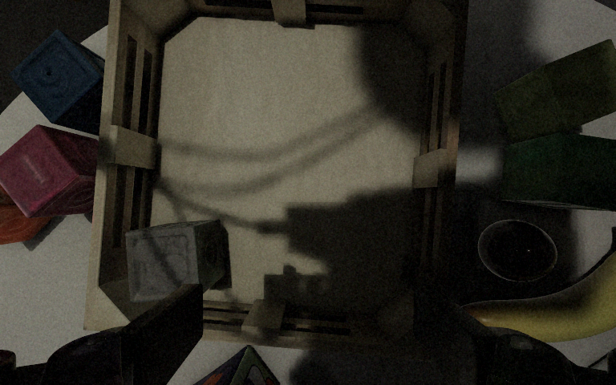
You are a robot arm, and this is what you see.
1. Next: the green block seen at (593, 184) or the point at (19, 132), which is closer to the camera?
green block seen at (593, 184)
2. Say the depth of the brown plum toy seen at (521, 260). In mm, please.
191
3. is the camera less than 430mm away from the point at (524, 11)
Yep
4. Which of the point at (53, 45) and the point at (168, 54) is the camera farther from?
point at (168, 54)
5. depth of the blue block seen at (57, 68)
In mm, please.
191
6. What is the distance between the camera and the point at (333, 281), in mm?
233
7. Say the depth of the point at (398, 381). In mm, please.
237
